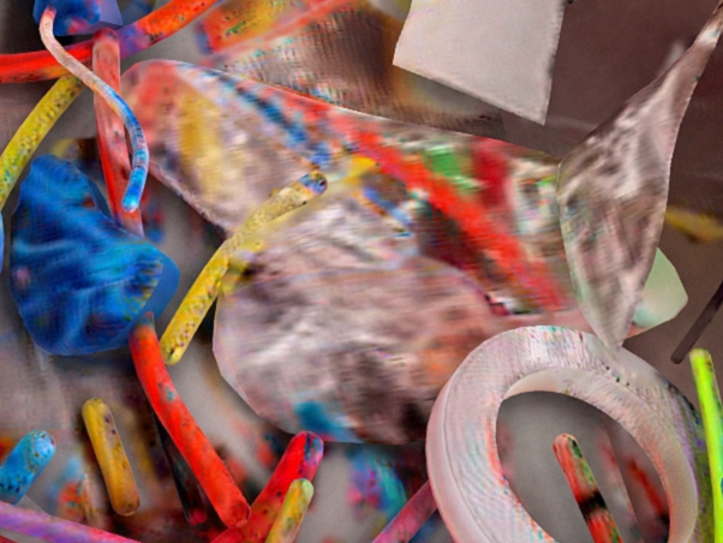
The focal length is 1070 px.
Query: Pick the farther one: the bent red pipe cleaner at 303,449 or point 290,102.
Result: Point 290,102 is the farther one.
Query: Where along the depth axis is the curved orange pipe cleaner at 192,7, counting from the camera, in m?
Result: I'd say 0.284 m.
Query: From the camera, how far is point 258,379, in m?
Result: That's 0.256 m.
Query: Find the depth of the curved yellow pipe cleaner at 4,184. Give it in m.
Result: That's 0.264 m.
Query: Is point 138,302 more distant from the camera than 0.15 m? Answer yes or no.
Result: yes
Query: From the camera, how far is point 435,197, in m?
Result: Somewhere near 0.282 m.
